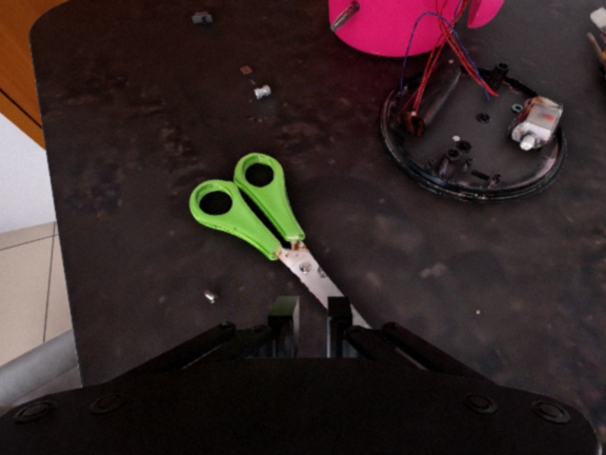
Query: Report the depth value at the spot at (15,95). I need it in metres. Leave out the unit.
Result: 0.707
Query: Please report the distance between the lens and the green scissors located at (274,205). I need it in metres. Leave out the unit.
Result: 0.170
Query: farther from camera: the spot at (329,284) than the black clock back cover located at (452,106)? True or false?
Result: false
Query: Depth to the spot at (163,265), please. I need it in metres. Leave out the unit.
Result: 0.166
Query: In the actual world, the green scissors located at (274,205) is how far from the spot at (163,265)? I need it in metres. Leave out the unit.
Result: 0.064
Query: distance camera the spot at (530,78)
I need it in metres. Leave out the unit.
Result: 0.214
Query: Depth reading at the spot at (431,364)? I need it in metres. Leave out the unit.
Result: 0.066
Query: From this vantage point, how far off is the spot at (573,394)? I need it in metres. Leave out the unit.
Result: 0.121
